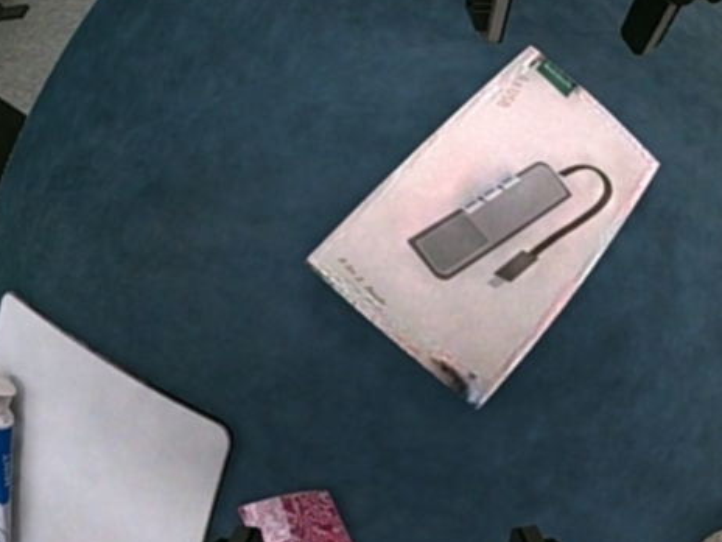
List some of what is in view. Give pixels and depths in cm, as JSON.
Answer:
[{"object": "pink card", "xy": [290, 538], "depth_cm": 19.4}]

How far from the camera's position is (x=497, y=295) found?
184 millimetres

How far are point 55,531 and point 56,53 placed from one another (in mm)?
1738

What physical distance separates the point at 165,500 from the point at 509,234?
0.812 feet

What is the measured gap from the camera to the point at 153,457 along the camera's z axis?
7.92 inches

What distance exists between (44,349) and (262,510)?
18.1cm

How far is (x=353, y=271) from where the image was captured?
0.19 metres

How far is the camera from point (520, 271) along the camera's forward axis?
18.5 centimetres

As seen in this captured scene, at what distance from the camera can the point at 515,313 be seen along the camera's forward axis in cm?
18.2

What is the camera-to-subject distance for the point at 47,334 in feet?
0.71

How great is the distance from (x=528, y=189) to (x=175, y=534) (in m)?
0.29

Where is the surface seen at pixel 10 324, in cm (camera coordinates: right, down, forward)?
(-26.3, 4.1, 22.0)

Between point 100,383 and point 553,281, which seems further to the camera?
point 100,383

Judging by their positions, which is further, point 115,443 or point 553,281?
point 115,443

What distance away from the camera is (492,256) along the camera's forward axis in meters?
0.19

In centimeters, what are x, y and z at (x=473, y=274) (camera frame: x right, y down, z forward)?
(5.3, 0.2, 18.6)

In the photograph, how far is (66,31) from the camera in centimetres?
115.3
